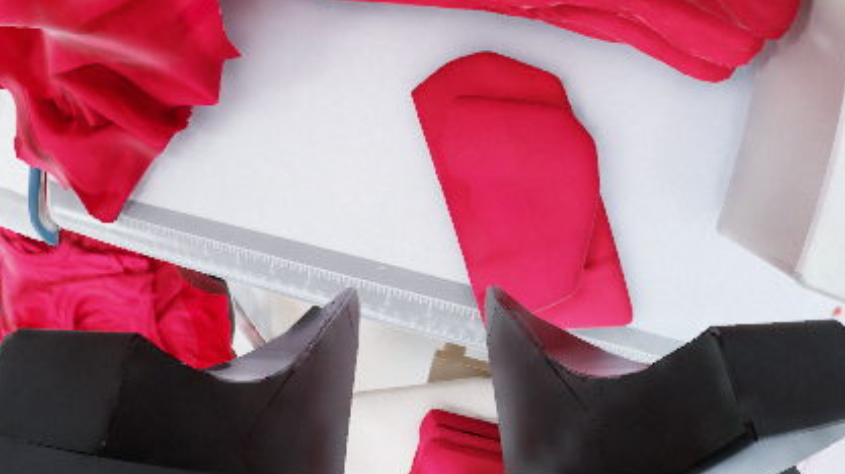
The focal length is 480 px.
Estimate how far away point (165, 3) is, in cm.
16.1
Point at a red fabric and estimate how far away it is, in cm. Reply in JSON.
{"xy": [521, 156], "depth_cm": 23.3}
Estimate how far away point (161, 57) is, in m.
0.19
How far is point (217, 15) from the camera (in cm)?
20.3
